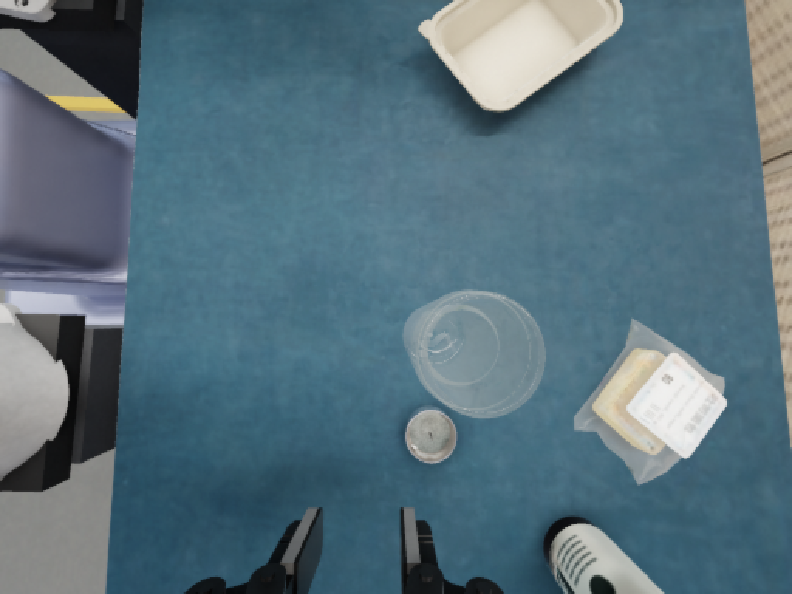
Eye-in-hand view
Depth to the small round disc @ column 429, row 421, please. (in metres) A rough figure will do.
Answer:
about 0.31m
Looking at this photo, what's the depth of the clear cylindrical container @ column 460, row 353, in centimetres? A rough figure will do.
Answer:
about 30cm
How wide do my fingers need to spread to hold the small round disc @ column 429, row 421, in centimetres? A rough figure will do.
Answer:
about 5cm
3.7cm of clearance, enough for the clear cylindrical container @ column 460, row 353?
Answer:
no
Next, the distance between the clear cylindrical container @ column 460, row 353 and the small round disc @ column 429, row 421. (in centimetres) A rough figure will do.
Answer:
about 8cm
